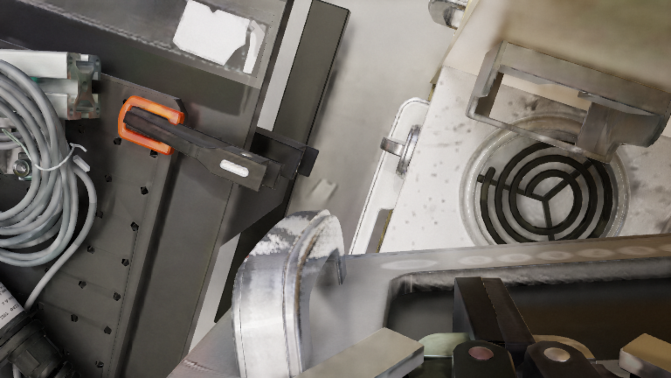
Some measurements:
Q1. What distance along the pointing axis separates the jaws from the silver knob?
A1. 41.0 centimeters

Q2. Which gripper-frame move puts the fingers right at pixel [127, 10]?
A2. left 17.9 centimeters, up 7.2 centimeters, forward 26.4 centimeters

Q3. What's the fingertip-to-target distance if the target is the coiled grey cable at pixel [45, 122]?
A3. 28.7 centimeters

Q4. How far should the end effector advance along its axis to be level with pixel [569, 16]?
A4. 1.6 centimeters

Q5. Which way should you move, and how far in each direction, so you point directly at pixel [569, 16]?
A5. right 2.2 centimeters, up 7.3 centimeters

Q6. Sideways, where's the silver knob compared to the fingertips?
A6. left 0.3 centimeters

Q7. In a straight line, how far is pixel [299, 171] from the fingertips?
A7. 32.1 centimeters

